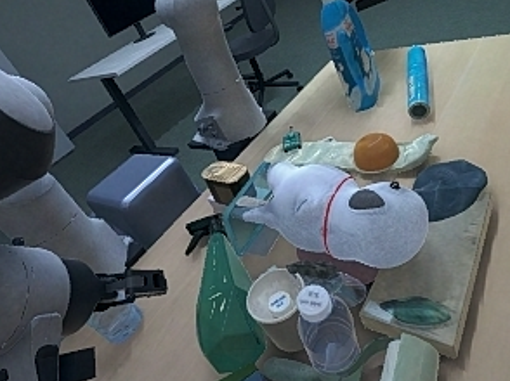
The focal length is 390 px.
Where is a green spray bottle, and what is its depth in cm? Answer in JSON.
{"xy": [236, 343], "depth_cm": 45.8}
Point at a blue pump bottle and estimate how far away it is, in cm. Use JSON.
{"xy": [356, 83], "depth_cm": 88.0}
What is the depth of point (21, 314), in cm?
29.1
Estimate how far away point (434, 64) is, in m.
0.960
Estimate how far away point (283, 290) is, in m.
0.497
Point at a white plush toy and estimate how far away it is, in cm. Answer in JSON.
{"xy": [318, 194], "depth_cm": 48.6}
